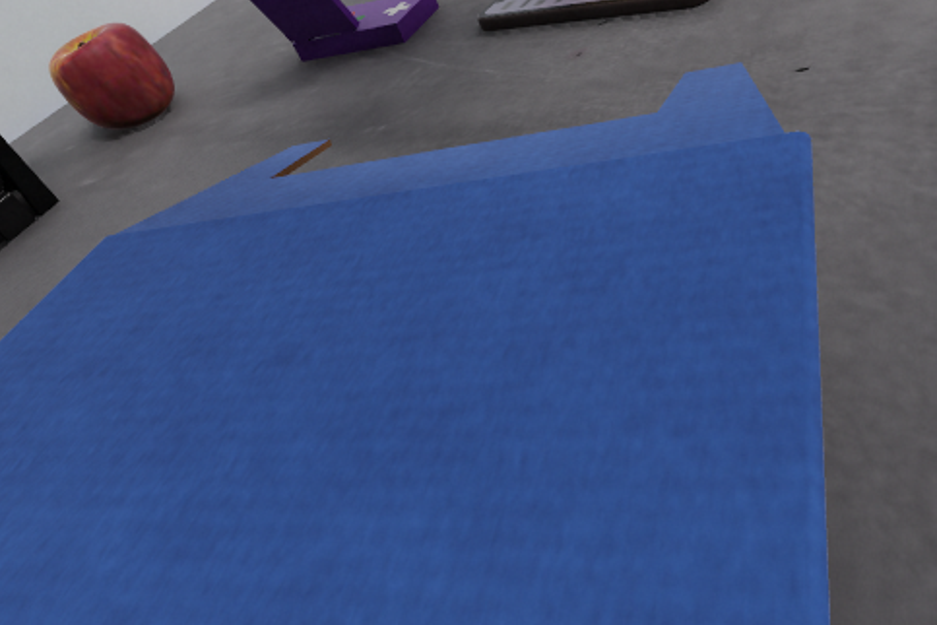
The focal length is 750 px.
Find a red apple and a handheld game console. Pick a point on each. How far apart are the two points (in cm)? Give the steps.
Red apple: pixel (119, 92), depth ~ 51.8 cm
Handheld game console: pixel (387, 24), depth ~ 50.3 cm
Difference in the image plane ~ 19.3 cm
Depth difference = 51.8 - 50.3 = 1.5 cm
Total distance = sqrt(difference in the image plane**2 + depth difference**2) = sqrt(19.3**2 + 1.5**2) = 19.4 cm
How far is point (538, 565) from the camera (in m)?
0.11
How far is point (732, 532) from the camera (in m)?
0.10
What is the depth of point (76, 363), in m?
0.19
